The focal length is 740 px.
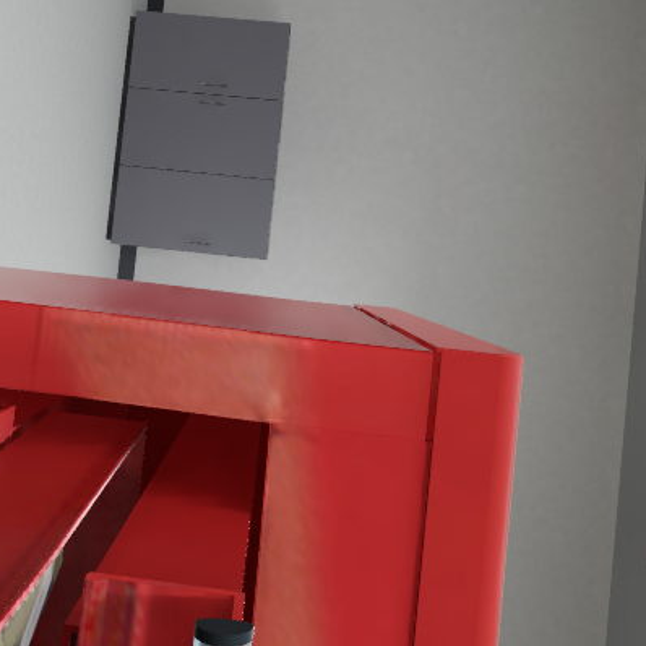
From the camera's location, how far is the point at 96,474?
0.22 metres

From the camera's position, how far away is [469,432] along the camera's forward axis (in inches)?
9.39

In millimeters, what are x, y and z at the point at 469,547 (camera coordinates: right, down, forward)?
(43, 66, 241)

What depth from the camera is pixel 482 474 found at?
240mm

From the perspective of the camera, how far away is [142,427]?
267 mm

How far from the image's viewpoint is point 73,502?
7.72 inches

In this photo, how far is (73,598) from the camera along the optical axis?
0.28 m

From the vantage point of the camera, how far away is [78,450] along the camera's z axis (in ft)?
0.78

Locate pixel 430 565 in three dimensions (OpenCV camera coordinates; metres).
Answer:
(0.031, 0.072, 0.241)

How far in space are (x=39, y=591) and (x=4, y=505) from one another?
72 mm

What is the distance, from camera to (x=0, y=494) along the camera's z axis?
19.4cm

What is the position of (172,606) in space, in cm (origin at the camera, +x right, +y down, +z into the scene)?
(-3.1, 5.7, 15.6)

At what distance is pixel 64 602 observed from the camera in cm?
28.1
